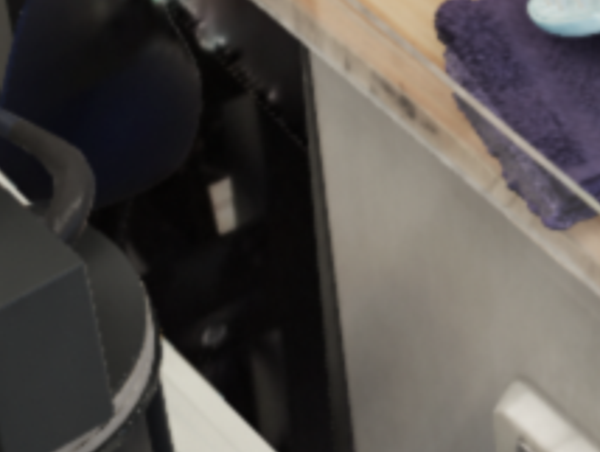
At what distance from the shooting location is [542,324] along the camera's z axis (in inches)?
36.05

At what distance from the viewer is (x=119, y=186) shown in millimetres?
1357

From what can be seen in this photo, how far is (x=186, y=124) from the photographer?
1.360m

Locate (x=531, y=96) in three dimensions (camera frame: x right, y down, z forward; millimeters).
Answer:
(68, -38, 857)

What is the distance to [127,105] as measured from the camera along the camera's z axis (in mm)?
1327

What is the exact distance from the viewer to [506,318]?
937 mm

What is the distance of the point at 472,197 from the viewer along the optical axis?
3.015 ft

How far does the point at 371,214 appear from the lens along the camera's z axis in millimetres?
993

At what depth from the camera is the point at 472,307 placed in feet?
3.135

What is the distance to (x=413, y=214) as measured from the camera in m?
0.963
